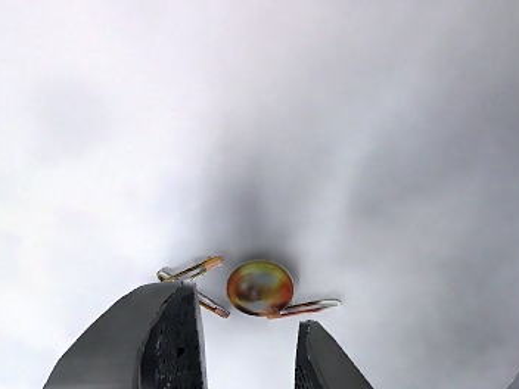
Give me the width of the shiny round button, please. 1.9 centimetres
The shiny round button is how far from the camera? 17.4 centimetres
